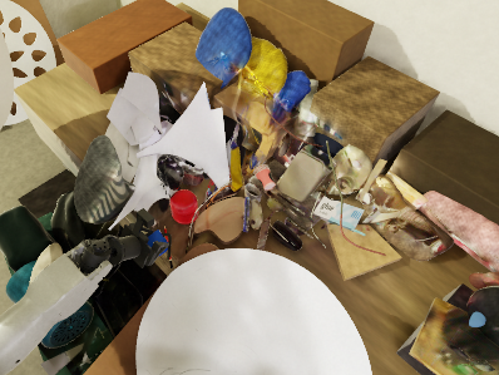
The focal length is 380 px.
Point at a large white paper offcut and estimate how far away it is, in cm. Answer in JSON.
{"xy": [191, 129], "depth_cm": 121.9}
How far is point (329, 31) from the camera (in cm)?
117.1
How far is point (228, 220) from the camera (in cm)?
116.5
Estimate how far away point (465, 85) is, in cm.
114.3
